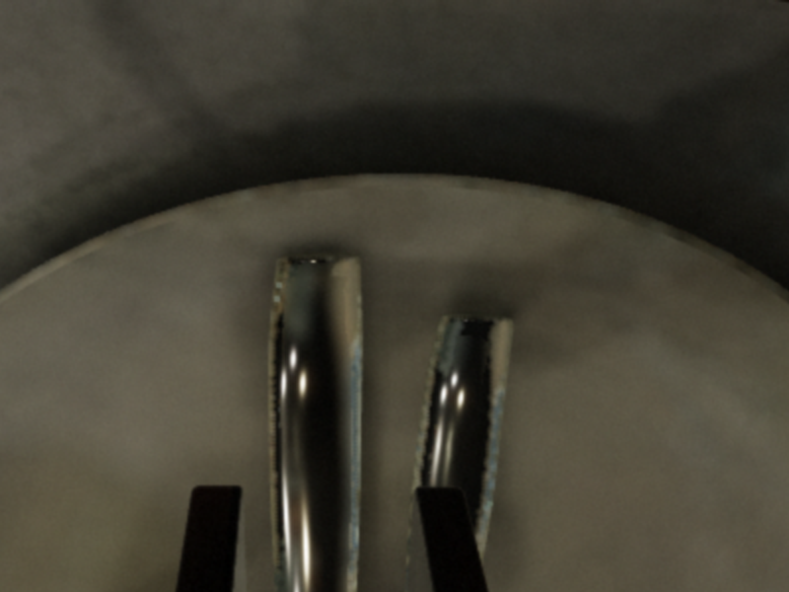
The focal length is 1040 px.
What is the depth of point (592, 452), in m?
0.199
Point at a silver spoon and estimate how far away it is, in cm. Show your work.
Position in the image: (304, 545)
Endpoints: (272, 551), (358, 551)
Size in pixels = 358 − 272 = 86 px
Real size ≈ 1.6 cm
Depth = focal length × real size ÷ size in pixels = 1040 × 1.6 ÷ 86 = 19.3 cm
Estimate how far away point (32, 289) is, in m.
0.156
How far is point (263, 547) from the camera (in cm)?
20.9
